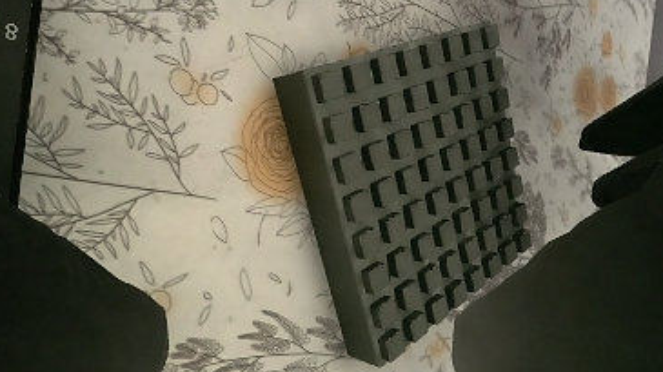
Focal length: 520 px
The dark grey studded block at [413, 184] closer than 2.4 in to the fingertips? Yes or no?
no
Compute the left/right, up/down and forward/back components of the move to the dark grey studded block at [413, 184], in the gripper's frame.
Move the gripper 1.6 in right, 0.6 in down and 5.0 in forward.
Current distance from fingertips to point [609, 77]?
I estimate 16.0 in.
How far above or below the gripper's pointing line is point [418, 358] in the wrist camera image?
Jog 4.5 in down.
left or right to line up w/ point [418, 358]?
The answer is right.
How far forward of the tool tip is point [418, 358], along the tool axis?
Roughly 5.7 in ahead of the tips.
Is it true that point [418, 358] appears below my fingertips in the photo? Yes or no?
Yes.
